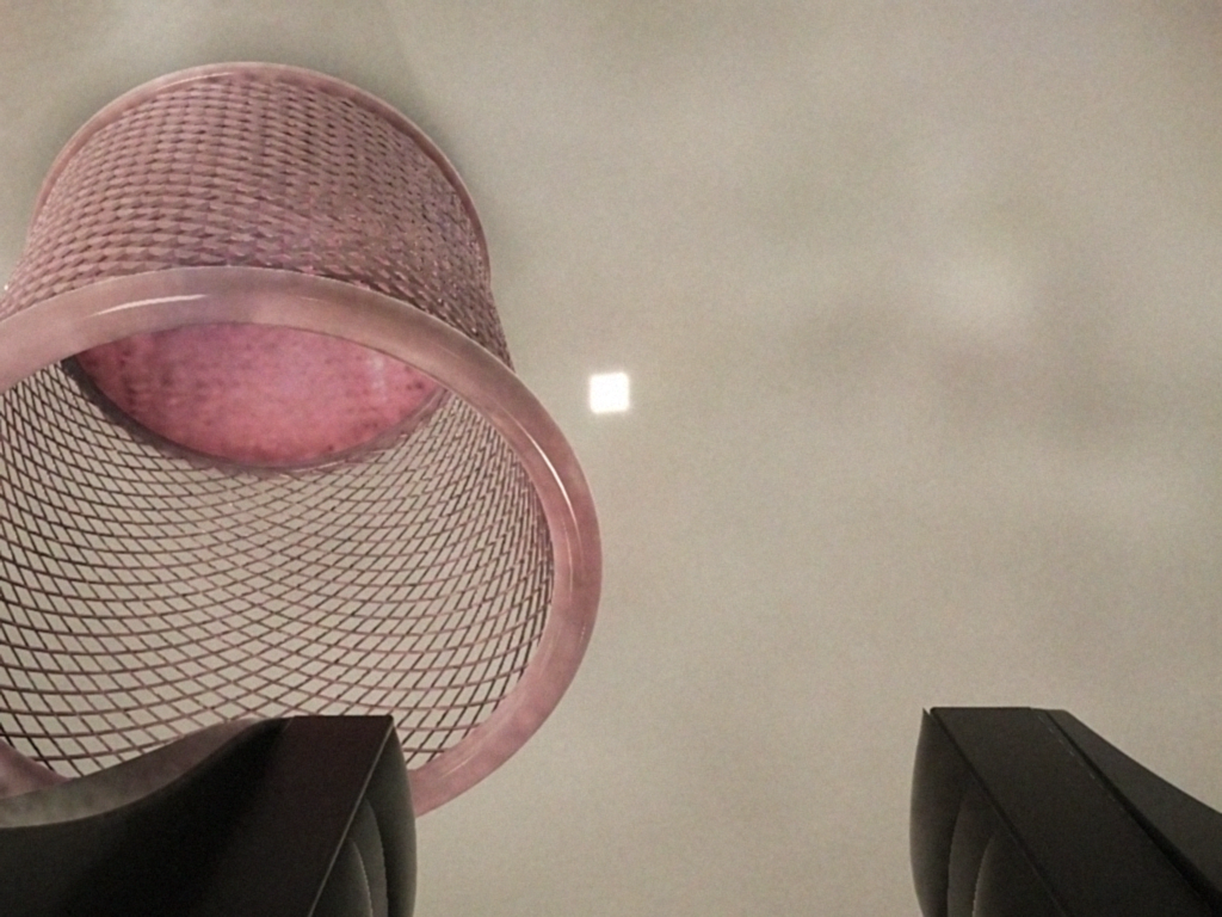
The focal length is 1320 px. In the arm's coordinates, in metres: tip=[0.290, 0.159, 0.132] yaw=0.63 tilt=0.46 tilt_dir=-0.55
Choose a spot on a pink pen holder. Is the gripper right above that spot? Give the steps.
Pink pen holder: pixel (345, 233)
Spot straight below the gripper: (574, 510)
Offset right in the picture ≈ -0.023 m
Offset up in the picture ≈ 0.024 m
Picture right, in the arm's axes = (cos(yaw), sin(yaw)) = (cos(0.63), sin(0.63)) = (0.808, 0.589)
Picture up, in the arm's axes = (-sin(yaw), cos(yaw)) = (-0.589, 0.808)
Move = offset right × picture right + offset up × picture up = -0.023 × (0.808, 0.589) + 0.024 × (-0.589, 0.808) = (-0.033, 0.006) m
New position = tip + move = (0.290, 0.159) + (-0.033, 0.006) = (0.257, 0.165) m
Length of the move = √((-0.033)² + 0.006²) = 0.034 m
Lined up (within 0.02 m)? 0.034 ≥ 0.02, so no
